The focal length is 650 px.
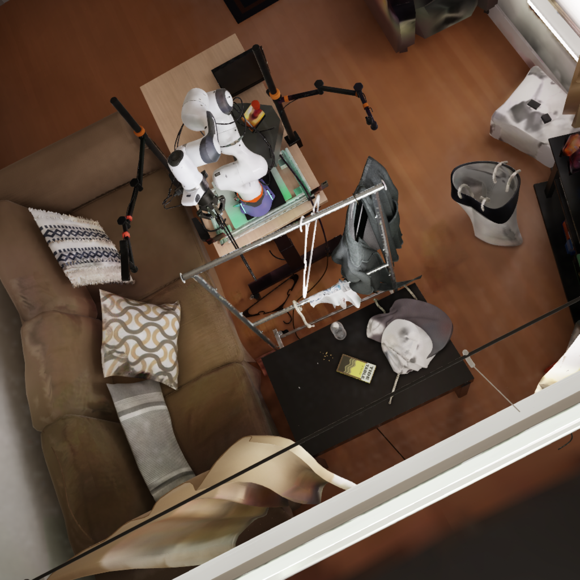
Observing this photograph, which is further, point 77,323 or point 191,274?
point 77,323

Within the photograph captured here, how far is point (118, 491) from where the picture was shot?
297.1 cm

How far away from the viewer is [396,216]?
2.73 meters

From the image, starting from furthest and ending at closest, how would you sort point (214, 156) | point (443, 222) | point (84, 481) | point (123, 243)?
point (443, 222), point (84, 481), point (123, 243), point (214, 156)

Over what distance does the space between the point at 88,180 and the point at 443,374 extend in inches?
88.78

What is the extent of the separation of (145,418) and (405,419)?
1.39 metres

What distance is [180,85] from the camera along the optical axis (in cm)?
361.4

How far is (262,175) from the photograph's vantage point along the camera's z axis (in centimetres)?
290.1

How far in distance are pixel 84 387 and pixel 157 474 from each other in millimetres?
575

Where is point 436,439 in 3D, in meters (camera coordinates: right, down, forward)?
(0.786, 0.801, 3.475)

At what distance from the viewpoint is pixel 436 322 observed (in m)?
3.17

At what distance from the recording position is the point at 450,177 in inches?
153.83

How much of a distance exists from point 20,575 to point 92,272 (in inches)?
57.30

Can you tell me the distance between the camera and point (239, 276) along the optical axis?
13.128 ft

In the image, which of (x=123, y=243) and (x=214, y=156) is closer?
(x=214, y=156)

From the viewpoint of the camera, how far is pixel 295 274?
3.92 m

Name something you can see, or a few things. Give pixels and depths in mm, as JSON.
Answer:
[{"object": "fringed pillow", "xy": [69, 238], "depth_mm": 3419}, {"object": "laundry basket", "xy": [489, 203], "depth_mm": 3739}, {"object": "gray striped pillow", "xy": [143, 406], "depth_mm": 3200}, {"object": "crumpled cloth", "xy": [406, 346], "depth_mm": 3113}, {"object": "wavy patterned pillow", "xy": [128, 352], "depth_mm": 3242}, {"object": "clothes rack", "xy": [264, 239], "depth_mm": 2215}]

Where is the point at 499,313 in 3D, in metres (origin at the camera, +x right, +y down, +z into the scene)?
(1.168, 0.131, 3.604)
